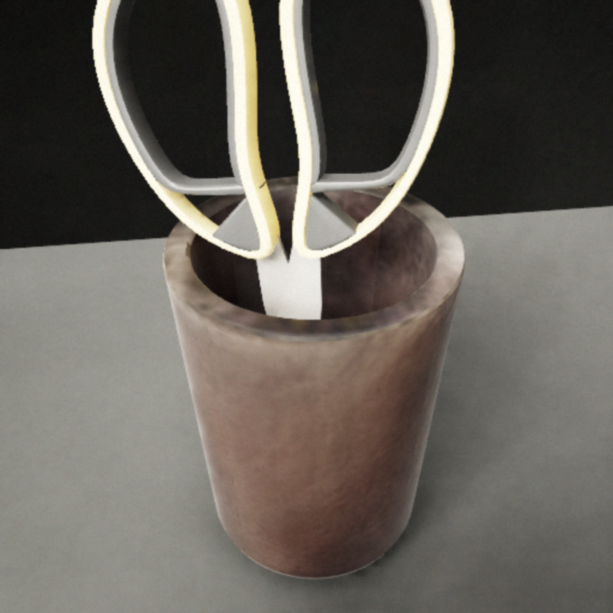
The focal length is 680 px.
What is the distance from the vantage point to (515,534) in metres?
0.24

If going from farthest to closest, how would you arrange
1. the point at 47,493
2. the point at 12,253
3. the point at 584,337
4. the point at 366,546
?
the point at 12,253 > the point at 584,337 > the point at 47,493 > the point at 366,546

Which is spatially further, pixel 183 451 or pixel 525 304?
pixel 525 304

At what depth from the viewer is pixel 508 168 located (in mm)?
771

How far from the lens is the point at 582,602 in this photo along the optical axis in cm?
21.6

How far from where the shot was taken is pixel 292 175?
74.4 cm

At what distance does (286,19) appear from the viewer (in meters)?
0.16

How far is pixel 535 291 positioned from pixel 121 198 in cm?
51.1

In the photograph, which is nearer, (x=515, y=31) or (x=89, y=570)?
(x=89, y=570)

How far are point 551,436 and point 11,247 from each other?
65.4 centimetres

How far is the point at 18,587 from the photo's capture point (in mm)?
222

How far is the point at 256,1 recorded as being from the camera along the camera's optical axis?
0.63 metres

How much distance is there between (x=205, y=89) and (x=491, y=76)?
0.29 metres

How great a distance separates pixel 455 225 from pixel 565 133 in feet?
1.40

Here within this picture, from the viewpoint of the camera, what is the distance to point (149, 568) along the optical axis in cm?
22.7

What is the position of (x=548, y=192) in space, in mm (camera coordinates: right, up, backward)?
(283, 133, -796)

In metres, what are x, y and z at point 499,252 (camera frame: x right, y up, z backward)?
(0.108, 0.030, -0.380)
